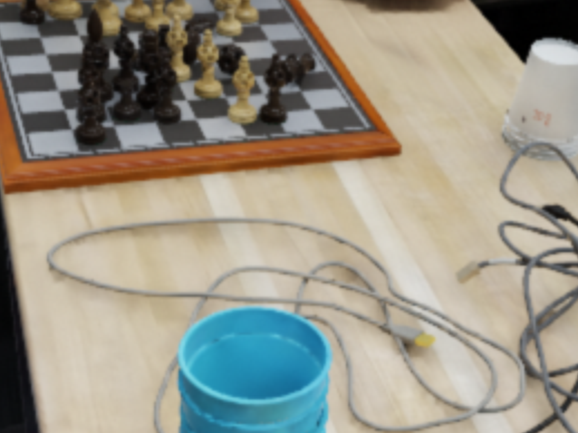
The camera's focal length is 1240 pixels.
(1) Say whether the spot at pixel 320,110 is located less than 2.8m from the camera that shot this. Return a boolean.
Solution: true
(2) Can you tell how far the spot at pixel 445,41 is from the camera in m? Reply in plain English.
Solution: Depth: 1.48m.
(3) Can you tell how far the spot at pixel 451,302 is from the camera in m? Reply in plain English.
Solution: It's 1.05m away.
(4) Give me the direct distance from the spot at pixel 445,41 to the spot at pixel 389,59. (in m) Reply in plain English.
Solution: Close to 0.09m.
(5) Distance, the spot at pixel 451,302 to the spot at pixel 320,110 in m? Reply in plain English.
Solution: They're about 0.31m apart.
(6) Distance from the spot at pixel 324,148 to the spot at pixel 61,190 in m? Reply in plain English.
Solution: Straight line: 0.25m.
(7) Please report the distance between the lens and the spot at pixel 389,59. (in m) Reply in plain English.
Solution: Estimated at 1.43m.
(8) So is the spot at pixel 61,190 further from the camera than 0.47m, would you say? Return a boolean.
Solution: true
